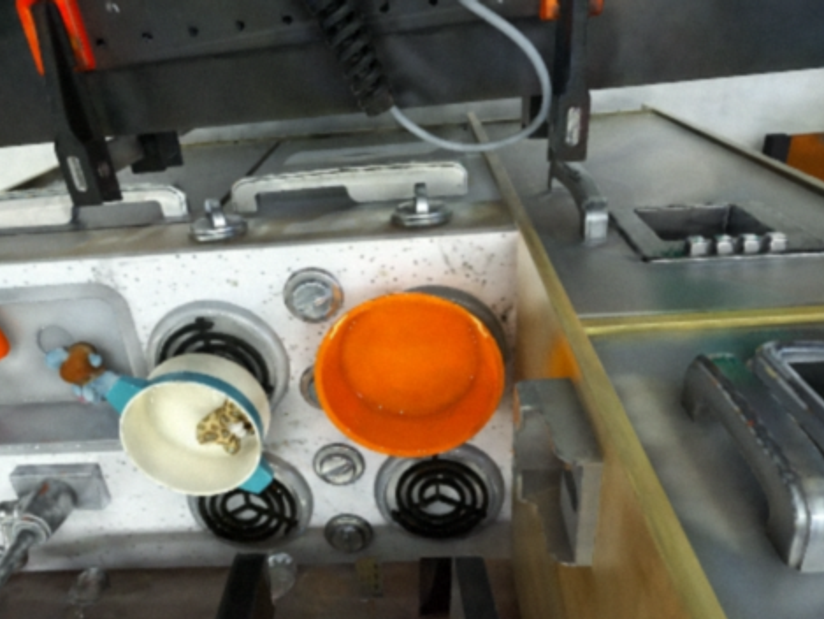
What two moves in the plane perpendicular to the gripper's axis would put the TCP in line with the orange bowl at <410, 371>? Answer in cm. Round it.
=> right by 3 centimetres, down by 15 centimetres
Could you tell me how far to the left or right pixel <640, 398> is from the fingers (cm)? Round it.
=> right by 13 centimetres
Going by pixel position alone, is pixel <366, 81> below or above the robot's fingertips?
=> above
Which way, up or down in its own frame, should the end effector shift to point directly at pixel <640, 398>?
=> down
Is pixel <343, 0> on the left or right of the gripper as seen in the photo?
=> left
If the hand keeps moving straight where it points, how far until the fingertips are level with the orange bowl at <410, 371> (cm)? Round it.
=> 42 centimetres
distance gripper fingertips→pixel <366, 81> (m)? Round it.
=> 0.26 metres
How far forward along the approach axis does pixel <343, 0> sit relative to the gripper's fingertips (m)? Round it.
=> 0.25 metres
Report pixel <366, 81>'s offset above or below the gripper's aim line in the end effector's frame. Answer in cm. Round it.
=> up by 9 centimetres
